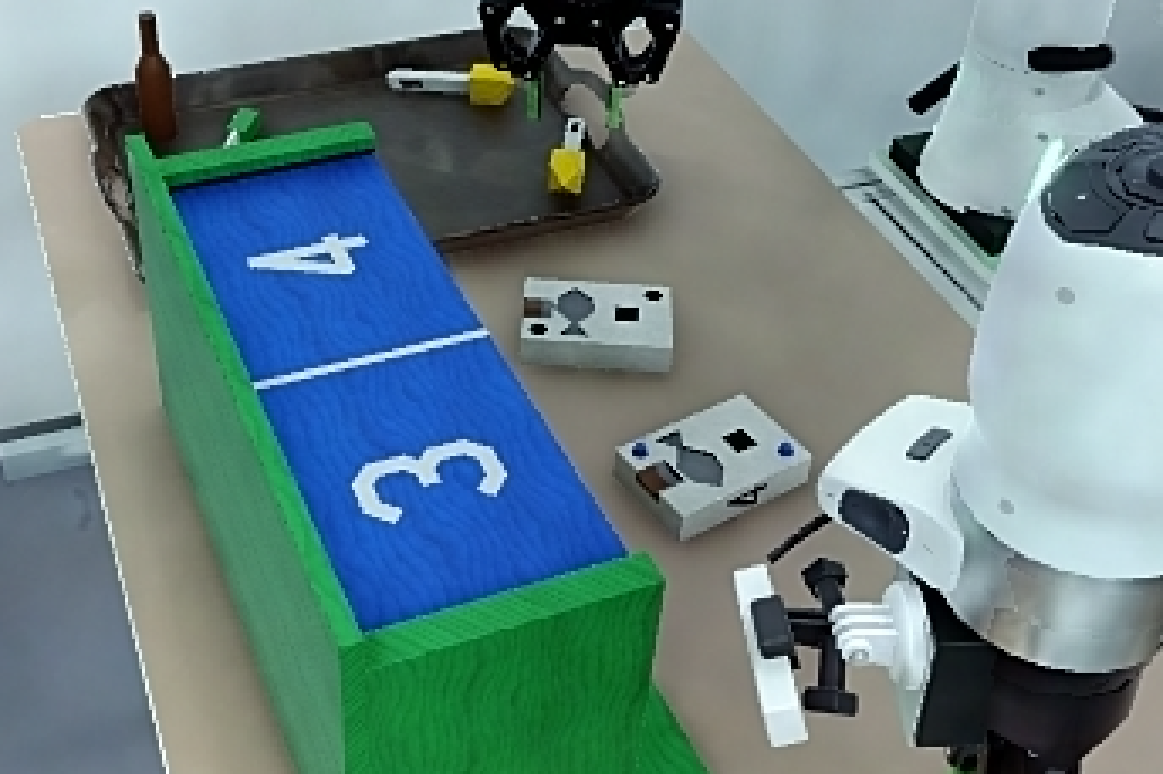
the white rectangular block seen at (630, 339) longest dimension (centimeters)	9.9
front-most of the rack, the white rectangular block seen at (630, 339)	rack
depth to the brown bottle (centimeters)	117.2
Euclidean distance the rack seen at (512, 731) to the white rectangular block seen at (630, 339) (centimeters)	39.8
